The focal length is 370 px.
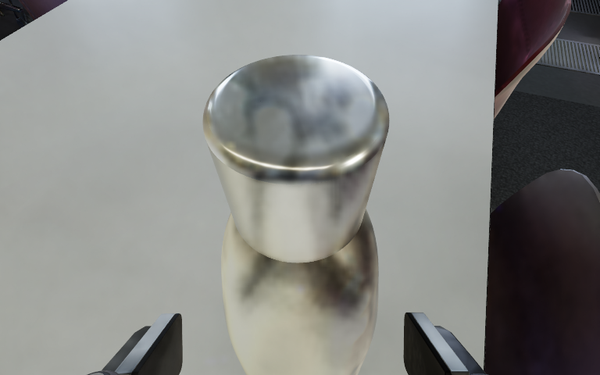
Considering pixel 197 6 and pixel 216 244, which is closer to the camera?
pixel 216 244

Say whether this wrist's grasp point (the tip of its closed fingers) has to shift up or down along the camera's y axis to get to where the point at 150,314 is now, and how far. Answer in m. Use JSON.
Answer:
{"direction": "down", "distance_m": 0.051}

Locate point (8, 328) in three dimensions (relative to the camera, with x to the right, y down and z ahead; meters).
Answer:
(-0.235, 0.114, 0.298)

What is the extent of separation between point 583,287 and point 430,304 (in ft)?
0.527

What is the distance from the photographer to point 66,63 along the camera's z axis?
547mm

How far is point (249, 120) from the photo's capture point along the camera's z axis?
76 millimetres

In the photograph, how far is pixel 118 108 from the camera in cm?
47.7

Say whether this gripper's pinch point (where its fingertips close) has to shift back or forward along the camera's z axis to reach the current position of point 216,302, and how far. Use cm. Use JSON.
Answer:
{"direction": "forward", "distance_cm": 16.4}

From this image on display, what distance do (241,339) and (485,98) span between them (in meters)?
0.467

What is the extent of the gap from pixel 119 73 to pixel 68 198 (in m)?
0.226

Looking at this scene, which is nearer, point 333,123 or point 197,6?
point 333,123

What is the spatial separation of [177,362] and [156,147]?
0.344m

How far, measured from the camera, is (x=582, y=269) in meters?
0.350

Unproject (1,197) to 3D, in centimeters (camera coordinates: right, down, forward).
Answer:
(-31.1, 1.0, 38.6)

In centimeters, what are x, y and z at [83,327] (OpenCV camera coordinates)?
(-17.4, 11.3, 29.8)

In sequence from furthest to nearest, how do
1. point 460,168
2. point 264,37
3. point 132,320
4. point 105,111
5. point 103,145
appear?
point 264,37 > point 105,111 > point 103,145 > point 460,168 > point 132,320

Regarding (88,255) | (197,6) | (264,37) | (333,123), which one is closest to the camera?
(333,123)

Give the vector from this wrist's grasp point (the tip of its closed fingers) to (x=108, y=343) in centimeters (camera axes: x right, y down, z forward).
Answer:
(-14.9, 6.9, 14.4)

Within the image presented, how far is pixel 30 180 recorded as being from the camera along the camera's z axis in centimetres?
40.1

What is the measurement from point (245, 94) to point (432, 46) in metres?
0.564

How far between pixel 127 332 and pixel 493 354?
42.2 centimetres

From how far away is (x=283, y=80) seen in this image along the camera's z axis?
8.5 centimetres

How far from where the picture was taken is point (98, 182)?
397mm

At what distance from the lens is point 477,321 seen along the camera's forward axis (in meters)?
0.297

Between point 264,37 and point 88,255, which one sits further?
point 264,37

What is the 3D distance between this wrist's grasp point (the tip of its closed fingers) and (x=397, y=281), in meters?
0.196

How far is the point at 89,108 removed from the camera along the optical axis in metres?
0.479
